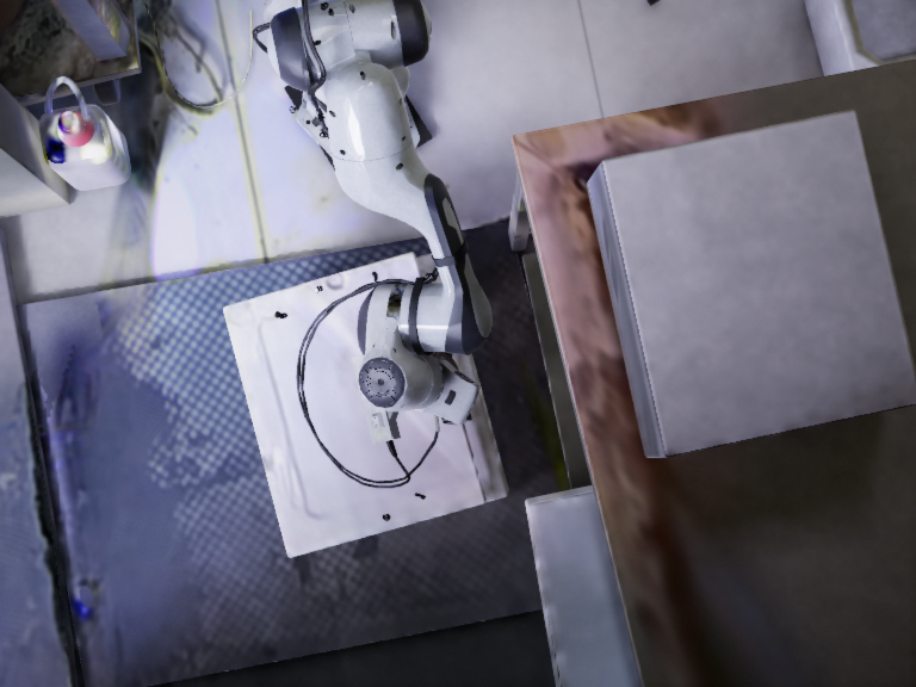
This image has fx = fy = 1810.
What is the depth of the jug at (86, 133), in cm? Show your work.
Physical span ≈ 11.8 cm
Opposite edges: (52, 168), (106, 115)
Apparent span = √((106 - 52)² + (168 - 115)²) = 76 px
Distance from the camera = focal length × physical span / apparent span = 1810 × 11.8 / 76 = 281.0 cm
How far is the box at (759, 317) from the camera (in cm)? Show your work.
Physical span ≈ 35.0 cm
Opposite edges: (720, 136), (784, 432)
Apparent span = √((784 - 720)² + (432 - 136)²) = 303 px
Distance from the camera = focal length × physical span / apparent span = 1810 × 35.0 / 303 = 209.1 cm
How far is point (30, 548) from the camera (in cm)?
297.0
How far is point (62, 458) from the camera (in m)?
3.008
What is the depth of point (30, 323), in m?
3.023
